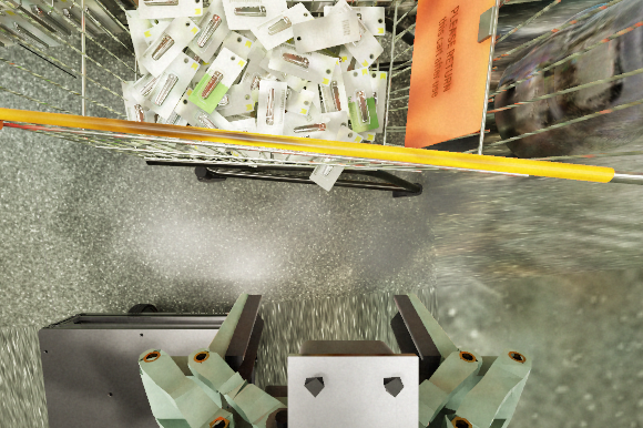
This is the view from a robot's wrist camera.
1. What's the minimum gripper opening that fits around the packet located at column 174, row 78, in inches? A rough figure will do. Say it as you would aloud.
Two inches
2. Need depth of the wire shopping cart located at column 462, row 61 from the camera. Answer in inches. A rough figure will do. Say it as you would aloud.
Sixteen inches
3. The nail clipper packet located at column 10, row 22 and the packet located at column 174, row 78: which one is nearer to the camera?
The packet
4. Let me check the distance from the packet located at column 174, row 78 to the nail clipper packet located at column 10, row 22. Answer in inches. A rough figure will do. Say it as you would aloud.
Seventeen inches
5. Along whichever side is longest, how long is the packet located at column 174, row 78, in inches? A rough figure will do. Say it as you would aloud.
Five inches
